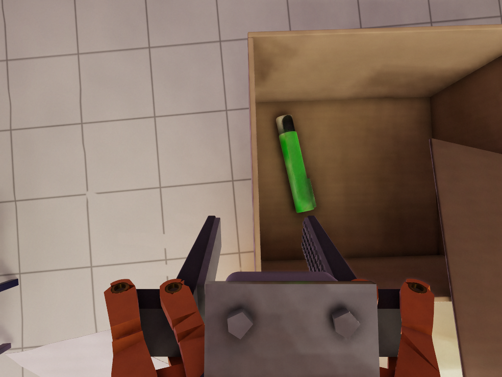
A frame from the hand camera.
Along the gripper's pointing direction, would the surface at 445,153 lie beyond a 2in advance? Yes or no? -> no
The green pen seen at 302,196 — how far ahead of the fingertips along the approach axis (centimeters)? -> 13.8cm
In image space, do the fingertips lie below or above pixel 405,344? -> above
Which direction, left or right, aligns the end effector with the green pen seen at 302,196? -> right
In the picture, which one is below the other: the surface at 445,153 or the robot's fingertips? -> the robot's fingertips
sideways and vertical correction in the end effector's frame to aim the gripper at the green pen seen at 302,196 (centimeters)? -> right by 5.1cm / down by 3.0cm
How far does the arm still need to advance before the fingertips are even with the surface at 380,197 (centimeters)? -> 15.5cm
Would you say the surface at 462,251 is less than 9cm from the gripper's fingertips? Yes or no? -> no
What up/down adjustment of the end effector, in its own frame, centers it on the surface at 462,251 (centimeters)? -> down by 2.1cm
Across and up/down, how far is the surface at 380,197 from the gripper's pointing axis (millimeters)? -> right by 146mm / down by 37mm
